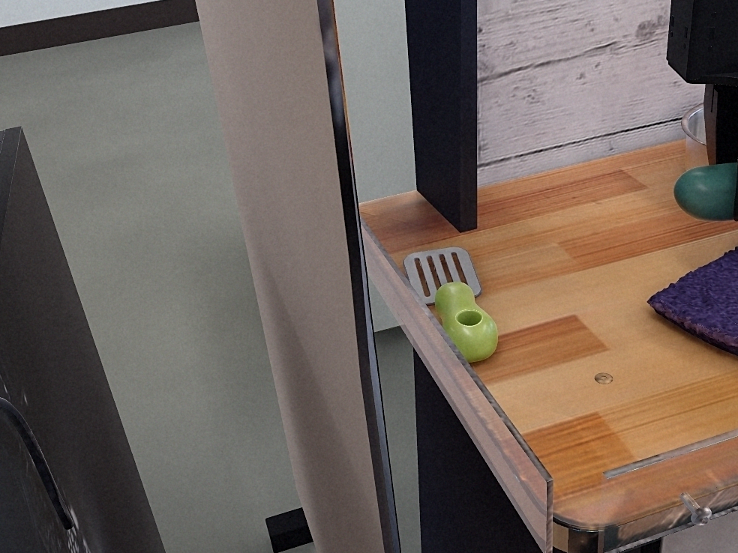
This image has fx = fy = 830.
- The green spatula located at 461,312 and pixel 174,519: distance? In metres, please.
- Approximately 0.76 metres
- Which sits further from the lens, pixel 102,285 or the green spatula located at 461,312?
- Pixel 102,285
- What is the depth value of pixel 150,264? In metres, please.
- Approximately 1.55 metres
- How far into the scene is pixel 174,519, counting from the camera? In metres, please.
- Approximately 0.99 metres
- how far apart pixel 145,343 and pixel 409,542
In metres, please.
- Approximately 0.60 metres
